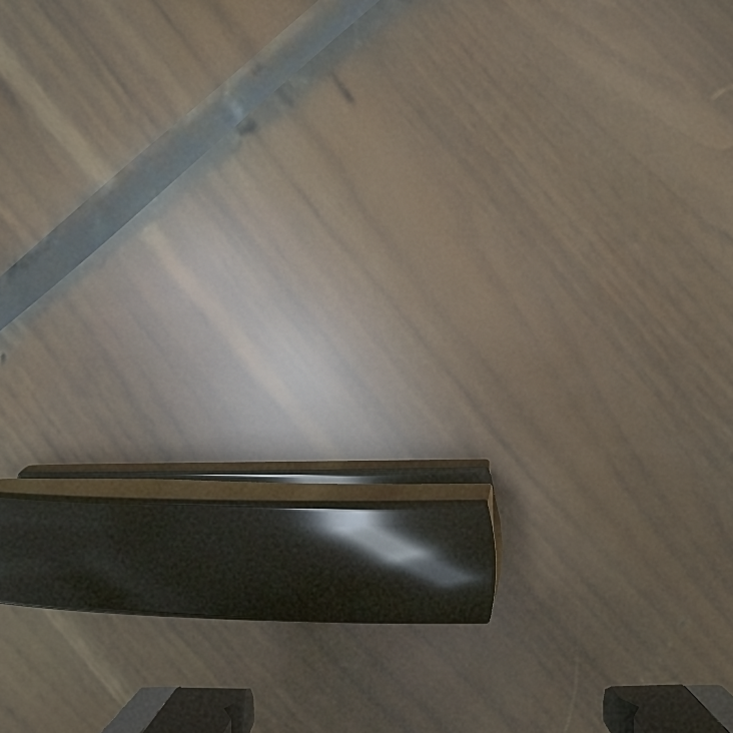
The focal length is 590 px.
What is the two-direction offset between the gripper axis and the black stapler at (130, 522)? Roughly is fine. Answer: Left: 7 centimeters; up: 1 centimeter
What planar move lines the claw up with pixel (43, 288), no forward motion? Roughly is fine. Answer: Left: 13 centimeters; up: 8 centimeters
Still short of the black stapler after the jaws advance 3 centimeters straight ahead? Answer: Yep
